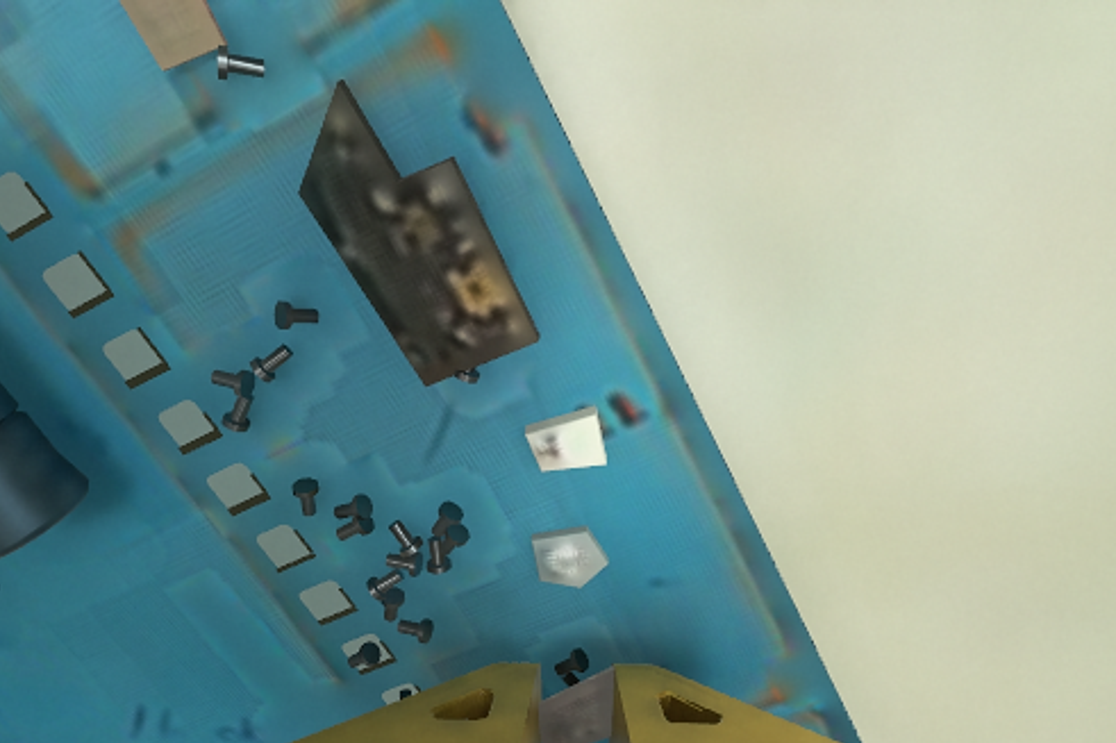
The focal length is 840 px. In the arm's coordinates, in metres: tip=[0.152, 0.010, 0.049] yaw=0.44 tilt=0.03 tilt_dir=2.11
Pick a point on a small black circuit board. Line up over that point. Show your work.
Small black circuit board: at (410, 228)
Spot straight below the gripper: (576, 667)
Error right in the image ≈ -0.016 m
Error up in the image ≈ 0.052 m
Image right, in the arm's axes = (cos(yaw), sin(yaw)) = (cos(0.44), sin(0.44)) = (0.905, 0.426)
Image up, in the arm's axes = (-sin(yaw), cos(yaw)) = (-0.426, 0.905)
Move = error right × image right + error up × image up = -0.016 × (0.905, 0.426) + 0.052 × (-0.426, 0.905) = (-0.037, 0.040) m
Goal = tip + move = (0.152, 0.010) + (-0.037, 0.040) = (0.115, 0.050) m
Distance to move = √((-0.037)² + 0.040²) = 0.054 m
Already lined up (within 0.02 m)? 0.054 ≥ 0.02, so no
